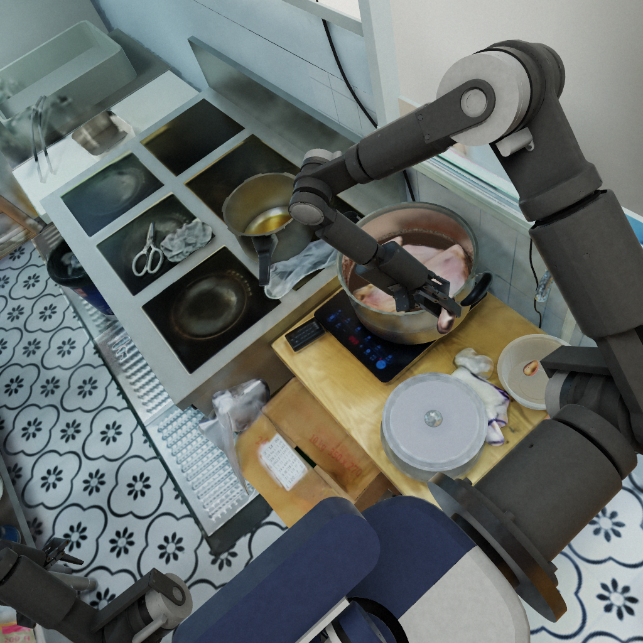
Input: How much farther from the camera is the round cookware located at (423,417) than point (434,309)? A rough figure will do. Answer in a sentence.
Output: The range offset of the round cookware located at (423,417) beyond point (434,309) is 0.2 meters.
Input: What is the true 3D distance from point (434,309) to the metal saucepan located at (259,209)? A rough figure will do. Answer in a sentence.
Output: A straight line from point (434,309) to the metal saucepan located at (259,209) would be 0.8 meters long.
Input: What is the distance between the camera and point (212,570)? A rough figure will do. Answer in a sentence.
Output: The distance from the camera to point (212,570) is 1.8 meters.
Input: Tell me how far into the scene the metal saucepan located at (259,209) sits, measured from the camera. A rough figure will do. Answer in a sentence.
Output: The camera is separated from the metal saucepan located at (259,209) by 1.5 meters.
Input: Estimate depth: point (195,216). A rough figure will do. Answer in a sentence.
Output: From the lens, point (195,216) is about 1.6 meters away.
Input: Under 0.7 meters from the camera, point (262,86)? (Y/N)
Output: N
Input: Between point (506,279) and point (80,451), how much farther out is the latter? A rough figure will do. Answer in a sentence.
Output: The difference in camera distance, point (80,451) minus point (506,279), is 1.0 meters.
